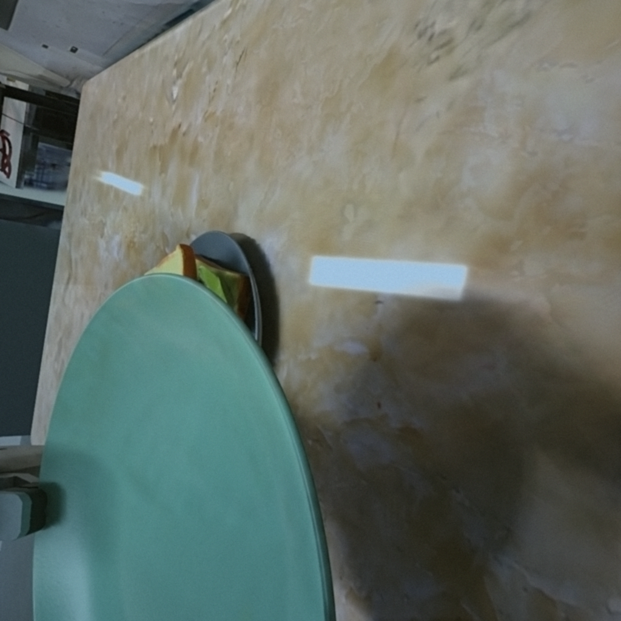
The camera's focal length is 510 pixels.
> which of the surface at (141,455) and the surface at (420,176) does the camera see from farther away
surface at (420,176)
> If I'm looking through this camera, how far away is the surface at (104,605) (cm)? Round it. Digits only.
20
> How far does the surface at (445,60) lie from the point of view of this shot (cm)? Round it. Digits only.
27
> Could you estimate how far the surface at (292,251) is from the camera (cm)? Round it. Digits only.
37
